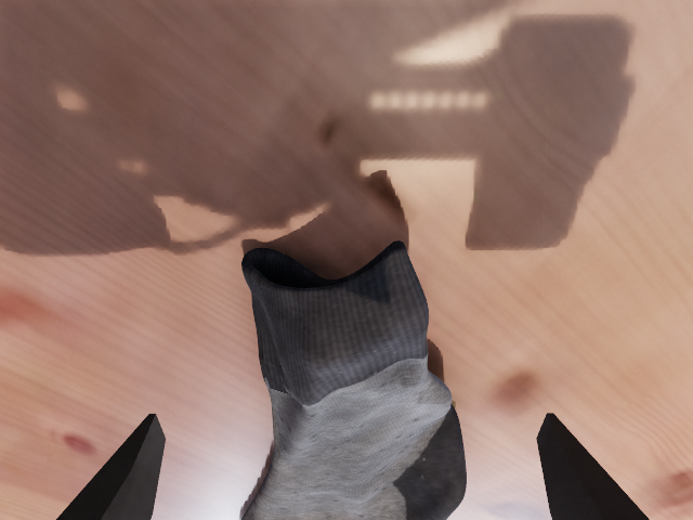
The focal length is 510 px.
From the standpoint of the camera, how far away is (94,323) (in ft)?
0.576

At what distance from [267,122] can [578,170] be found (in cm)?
8.5

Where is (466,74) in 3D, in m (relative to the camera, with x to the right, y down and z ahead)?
(0.029, -0.045, 0.124)

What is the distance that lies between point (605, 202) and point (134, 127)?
13.1cm

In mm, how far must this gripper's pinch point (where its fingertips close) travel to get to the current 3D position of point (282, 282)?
56

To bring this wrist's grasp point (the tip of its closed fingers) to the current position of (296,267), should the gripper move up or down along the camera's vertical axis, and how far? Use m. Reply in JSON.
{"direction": "up", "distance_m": 0.038}

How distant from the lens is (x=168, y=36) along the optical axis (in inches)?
4.62

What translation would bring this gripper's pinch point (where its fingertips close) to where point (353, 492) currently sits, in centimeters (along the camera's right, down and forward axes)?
(0.2, 5.8, 9.6)

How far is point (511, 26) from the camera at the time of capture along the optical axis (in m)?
0.117

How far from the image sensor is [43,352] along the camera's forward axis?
185 mm

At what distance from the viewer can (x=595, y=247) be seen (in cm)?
15.8

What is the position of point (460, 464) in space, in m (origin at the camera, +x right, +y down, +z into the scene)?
(0.045, 0.080, 0.201)

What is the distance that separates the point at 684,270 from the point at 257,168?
0.453 feet

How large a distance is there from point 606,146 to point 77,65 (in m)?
0.135

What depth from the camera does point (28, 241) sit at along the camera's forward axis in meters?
0.153

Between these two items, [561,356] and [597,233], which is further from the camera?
[561,356]

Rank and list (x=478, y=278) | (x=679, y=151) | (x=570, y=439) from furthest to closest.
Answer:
(x=478, y=278) > (x=679, y=151) > (x=570, y=439)

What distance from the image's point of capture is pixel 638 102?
0.129 metres

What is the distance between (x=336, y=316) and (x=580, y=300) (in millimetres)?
89

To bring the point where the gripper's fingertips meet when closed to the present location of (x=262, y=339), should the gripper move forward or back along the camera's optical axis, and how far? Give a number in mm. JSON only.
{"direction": "forward", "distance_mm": 55}

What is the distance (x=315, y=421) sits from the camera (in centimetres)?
17.5

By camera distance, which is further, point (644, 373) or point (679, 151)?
point (644, 373)

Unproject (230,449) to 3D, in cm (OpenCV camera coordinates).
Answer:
(-5.2, 8.4, 22.6)

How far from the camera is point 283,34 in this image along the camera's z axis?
0.385ft

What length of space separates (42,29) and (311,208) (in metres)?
0.076

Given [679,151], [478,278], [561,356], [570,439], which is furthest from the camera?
[561,356]
